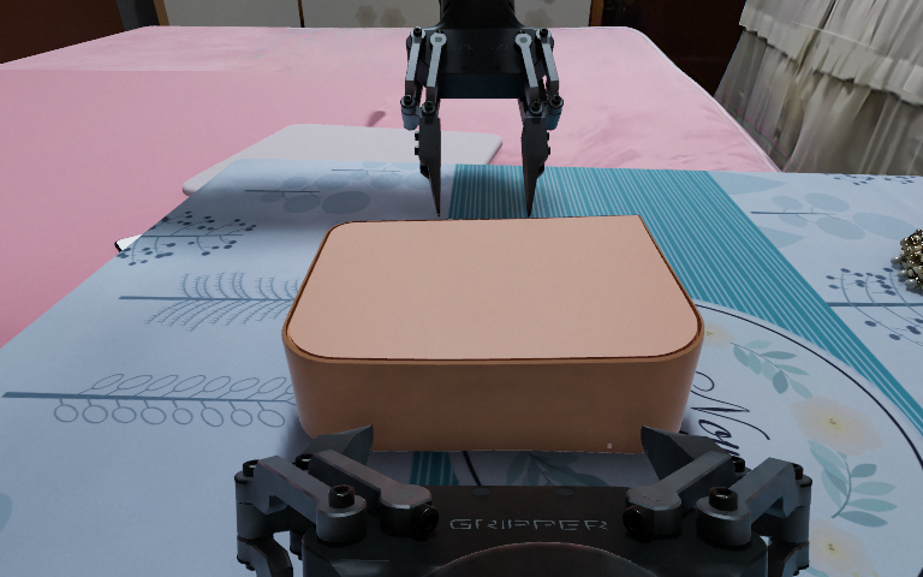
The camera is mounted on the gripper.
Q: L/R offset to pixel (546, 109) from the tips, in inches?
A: Roughly 1.2 inches right for pixel (546, 109).
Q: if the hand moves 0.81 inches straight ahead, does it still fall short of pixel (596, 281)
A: yes
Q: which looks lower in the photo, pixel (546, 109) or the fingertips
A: In the photo, the fingertips appear lower than pixel (546, 109).
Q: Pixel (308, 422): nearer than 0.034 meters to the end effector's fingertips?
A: no
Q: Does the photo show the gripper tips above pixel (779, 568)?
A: Yes.
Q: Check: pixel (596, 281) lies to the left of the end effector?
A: no
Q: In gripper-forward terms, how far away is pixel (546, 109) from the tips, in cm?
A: 12.4 centimeters along the approach axis.
